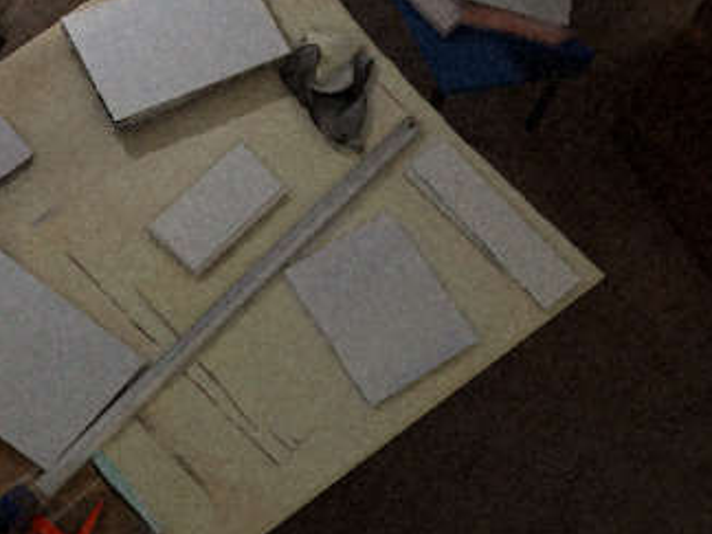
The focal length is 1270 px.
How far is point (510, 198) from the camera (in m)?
2.125
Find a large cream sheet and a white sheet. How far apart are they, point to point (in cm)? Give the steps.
Large cream sheet: pixel (291, 385), depth ≈ 192.3 cm
White sheet: pixel (379, 280), depth ≈ 201.2 cm
Difference across the image ≈ 19.6 cm
Depth difference = 201.2 − 192.3 = 8.9 cm
Straight-line distance = √(difference across the image² + depth difference²) = √(19.6² + 8.9²) = 21.5 cm
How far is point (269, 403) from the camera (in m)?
1.906
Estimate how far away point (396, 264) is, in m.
2.028
